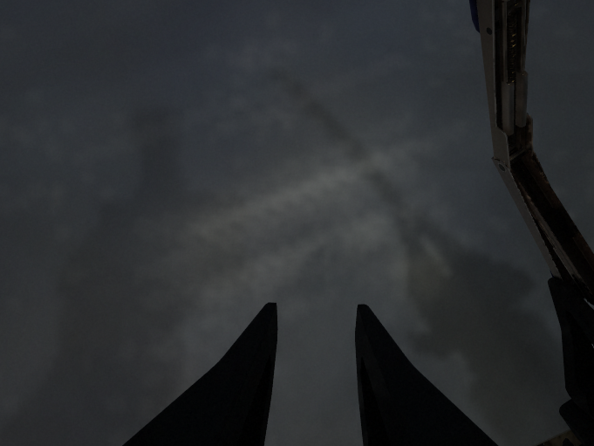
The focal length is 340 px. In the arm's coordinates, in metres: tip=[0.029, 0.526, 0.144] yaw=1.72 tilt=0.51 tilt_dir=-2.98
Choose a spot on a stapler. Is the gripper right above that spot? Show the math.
Stapler: at (576, 264)
Where the gripper would land: (319, 252)
Gap right in the image: about 0.120 m
Gap up in the image: about 0.013 m (measured parallel to the ground, though from here the point appears below the landing spot)
Image right, in the arm's axes = (cos(yaw), sin(yaw)) = (cos(1.72), sin(1.72)) = (-0.149, 0.989)
Image up, in the arm's axes = (-sin(yaw), cos(yaw)) = (-0.989, -0.149)
Move = gap right * image right + gap up * image up = 0.120 * (-0.149, 0.989) + 0.013 * (-0.989, -0.149) = (-0.031, 0.117) m
New position = tip + move = (0.029, 0.526) + (-0.031, 0.117) = (-0.002, 0.643) m
Distance to move = sqrt((-0.031)^2 + 0.117^2) = 0.121 m
Lined up (within 0.02 m)? 0.121 >= 0.02, so no
